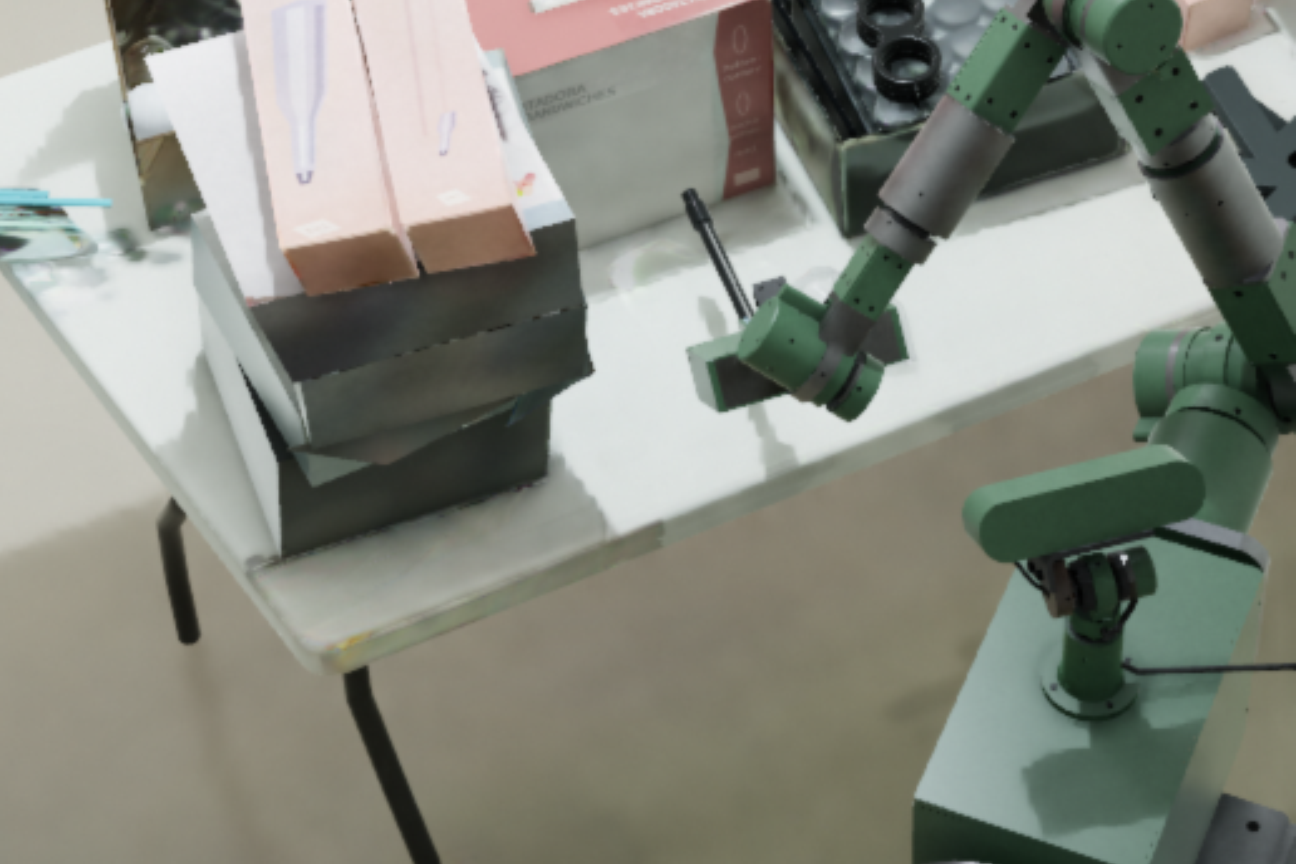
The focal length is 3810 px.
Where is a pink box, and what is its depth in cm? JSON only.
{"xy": [310, 164], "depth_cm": 279.8}
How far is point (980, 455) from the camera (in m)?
3.970
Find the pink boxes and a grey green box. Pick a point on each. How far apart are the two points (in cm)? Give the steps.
Pink boxes: pixel (450, 194), depth ≈ 276.2 cm
Grey green box: pixel (367, 425), depth ≈ 290.2 cm
Difference across the image ≈ 18.7 cm
Depth difference = 290.2 - 276.2 = 14.0 cm
Distance = sqrt(difference across the image^2 + depth difference^2) = sqrt(18.7^2 + 14.0^2) = 23.4 cm
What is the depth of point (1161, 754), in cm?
258.2
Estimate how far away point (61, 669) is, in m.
3.905
